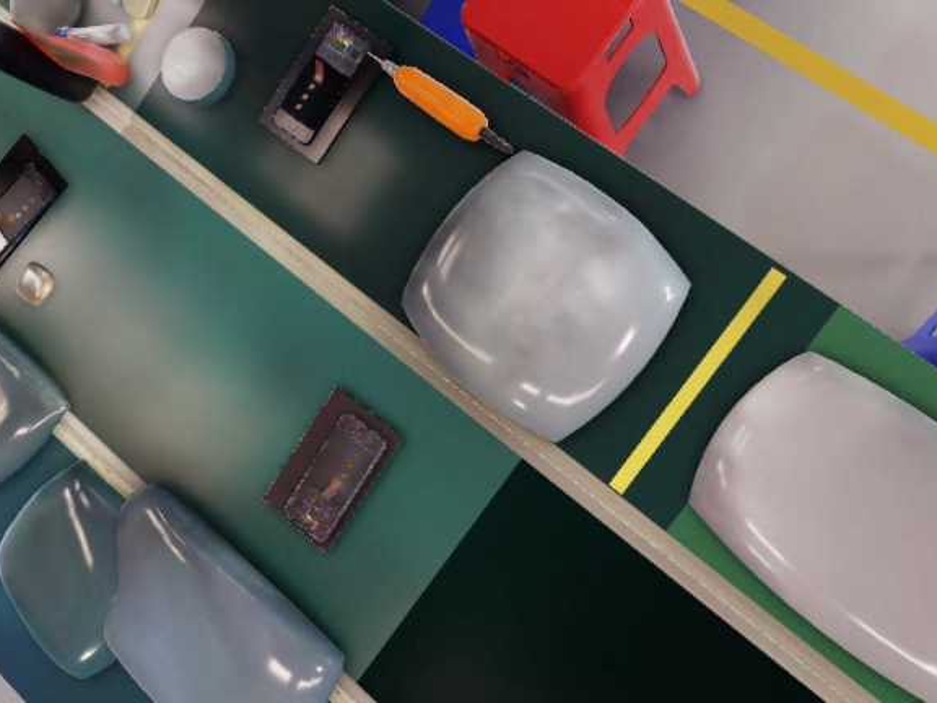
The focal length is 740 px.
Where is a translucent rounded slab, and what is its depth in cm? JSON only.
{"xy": [65, 528], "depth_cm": 106.5}
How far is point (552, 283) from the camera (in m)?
0.904
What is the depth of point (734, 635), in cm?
89.0
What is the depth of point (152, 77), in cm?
112.4
